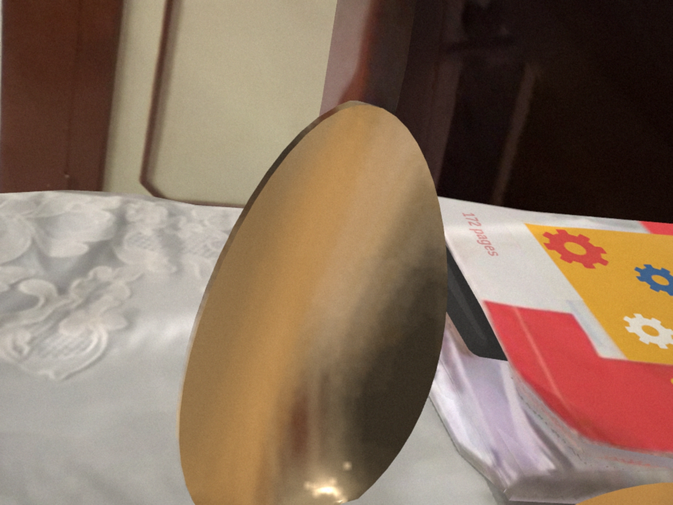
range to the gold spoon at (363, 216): 0.08 meters
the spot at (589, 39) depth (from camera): 0.47 meters
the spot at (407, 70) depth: 0.45 meters
